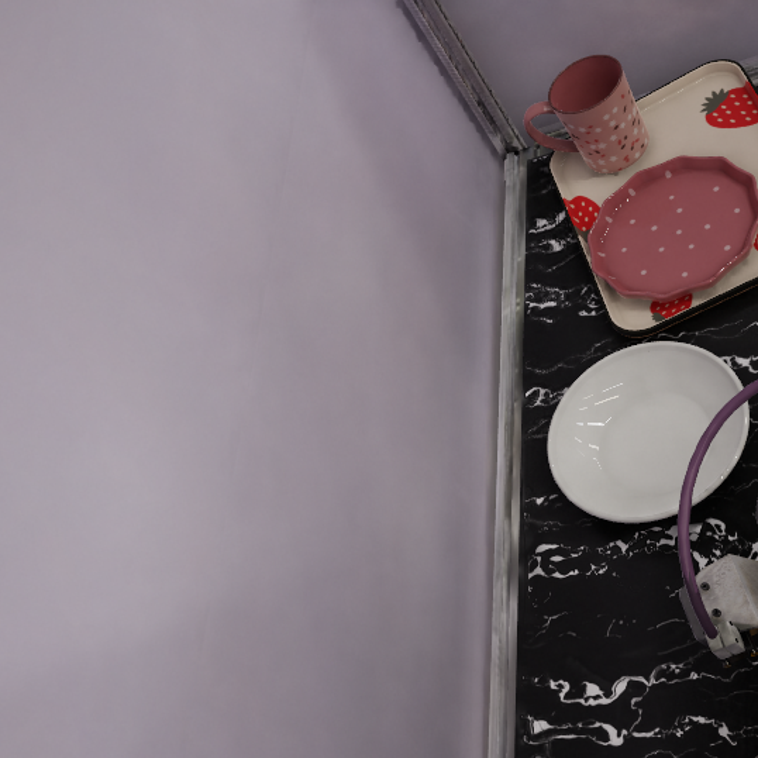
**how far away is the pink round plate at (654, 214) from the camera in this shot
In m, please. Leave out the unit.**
1.28

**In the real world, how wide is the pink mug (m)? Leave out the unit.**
0.14

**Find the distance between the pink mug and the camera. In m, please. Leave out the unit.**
1.36

